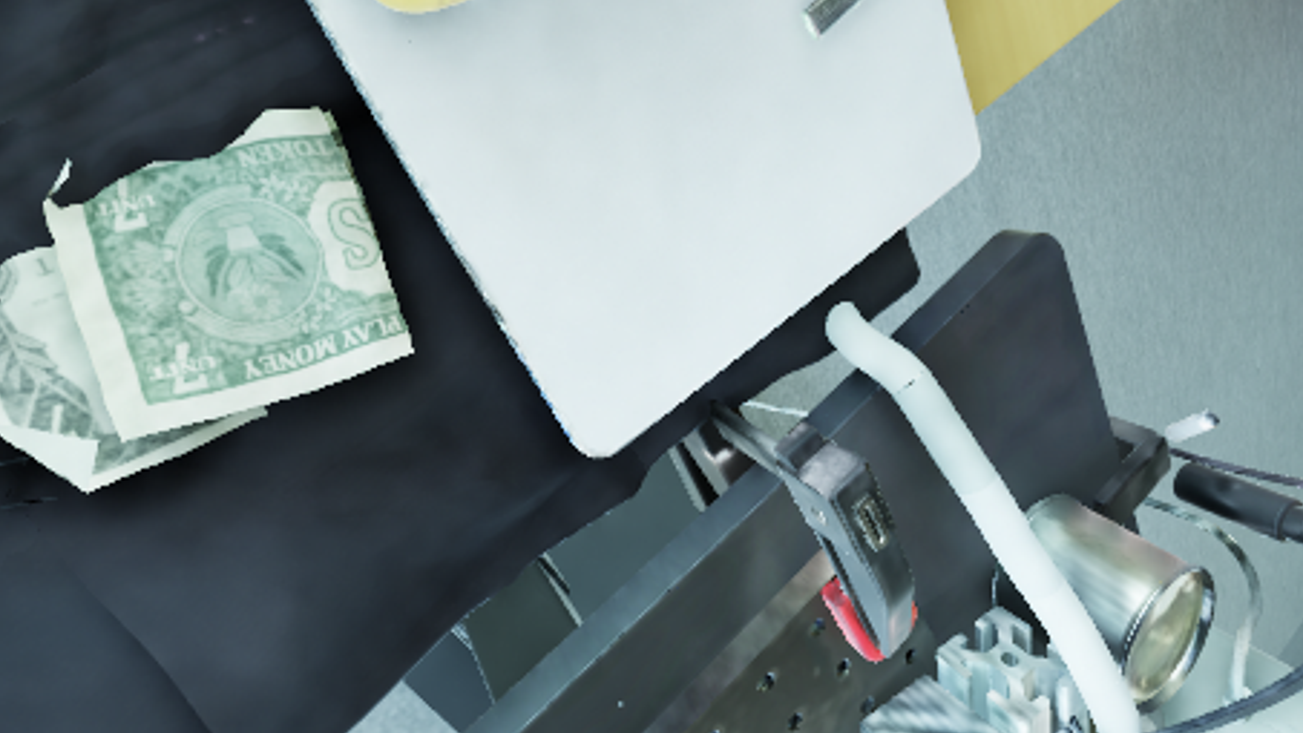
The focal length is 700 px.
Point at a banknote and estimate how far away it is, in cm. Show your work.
Position in the image: (202, 280)
Endpoints: (118, 180), (221, 433)
Apparent size = √((221 − 118)² + (433 − 180)²) = 273 px
Real size ≈ 6.3 cm
Depth = focal length × real size ÷ apparent size = 700 × 6.3 ÷ 273 = 16.2 cm
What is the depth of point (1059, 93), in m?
1.425
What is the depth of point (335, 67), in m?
0.173
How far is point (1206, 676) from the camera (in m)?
0.322
